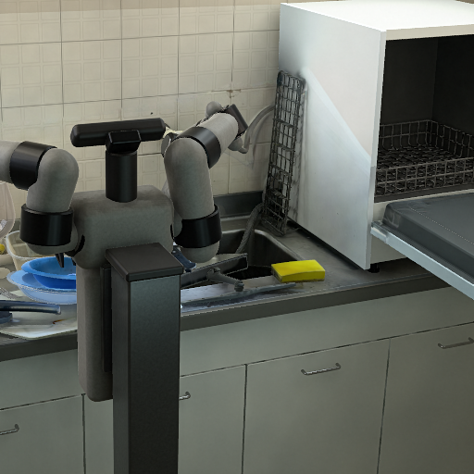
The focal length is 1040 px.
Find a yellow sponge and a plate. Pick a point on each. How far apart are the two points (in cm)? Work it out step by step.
Yellow sponge: pixel (301, 273), depth ≈ 255.4 cm
Plate: pixel (30, 293), depth ≈ 231.2 cm
Difference in the image plane ≈ 62.0 cm
Depth difference = 255.4 - 231.2 = 24.2 cm
Total distance = √(difference in the image plane² + depth difference²) = √(62.0² + 24.2²) = 66.6 cm
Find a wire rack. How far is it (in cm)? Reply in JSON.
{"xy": [299, 91], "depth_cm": 273.6}
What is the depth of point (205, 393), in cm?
252.5
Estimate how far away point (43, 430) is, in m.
2.37
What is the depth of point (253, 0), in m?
2.81
